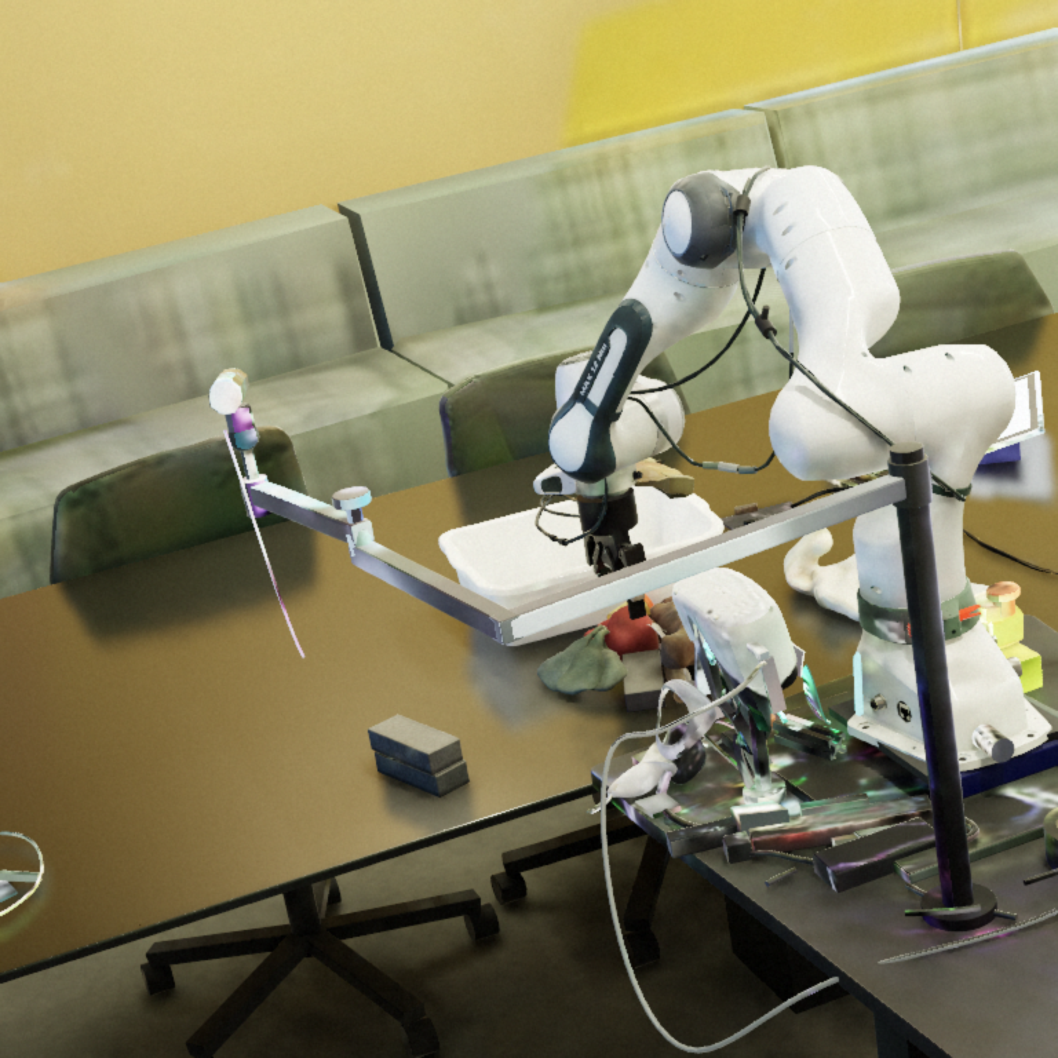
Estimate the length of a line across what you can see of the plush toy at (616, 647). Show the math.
Real span: about 15.8 cm
Endpoints: (555, 691), (652, 622)
Span in the image = sqrt((652 - 555)^2 + (691 - 622)^2) = 119 px
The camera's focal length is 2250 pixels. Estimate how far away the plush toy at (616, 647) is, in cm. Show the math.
Distance = focal length * real span / span in the image = 2250 * 15.8 / 119 = 298.7 cm
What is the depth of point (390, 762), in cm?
274.2
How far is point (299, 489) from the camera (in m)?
3.759
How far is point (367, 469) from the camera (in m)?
4.847
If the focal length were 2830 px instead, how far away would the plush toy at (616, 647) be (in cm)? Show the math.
Distance = focal length * real span / span in the image = 2830 * 15.8 / 119 = 375.7 cm
